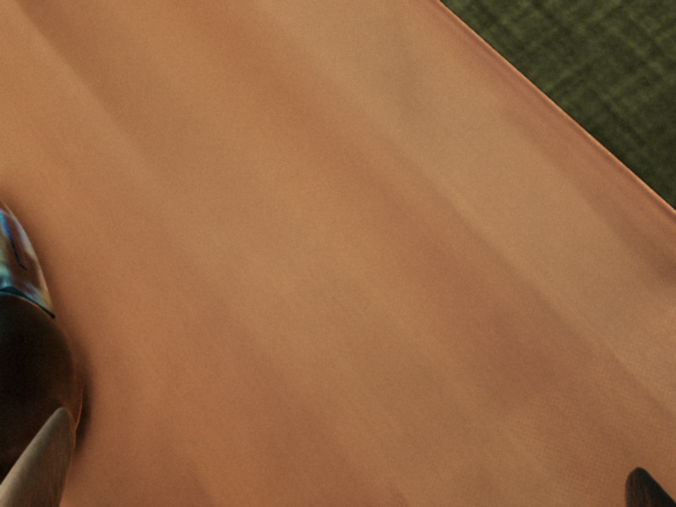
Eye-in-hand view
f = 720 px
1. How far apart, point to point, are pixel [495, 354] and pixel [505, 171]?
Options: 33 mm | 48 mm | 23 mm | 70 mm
70 mm
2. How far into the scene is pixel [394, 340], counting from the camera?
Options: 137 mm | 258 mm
258 mm
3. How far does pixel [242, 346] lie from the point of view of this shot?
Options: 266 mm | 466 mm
266 mm
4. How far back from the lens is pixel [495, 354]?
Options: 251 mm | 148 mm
251 mm
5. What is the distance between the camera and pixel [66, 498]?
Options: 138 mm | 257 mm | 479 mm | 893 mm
257 mm
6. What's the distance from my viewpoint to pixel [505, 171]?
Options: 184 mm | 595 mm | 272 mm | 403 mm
272 mm
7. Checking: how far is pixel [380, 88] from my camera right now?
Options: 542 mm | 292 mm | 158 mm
292 mm
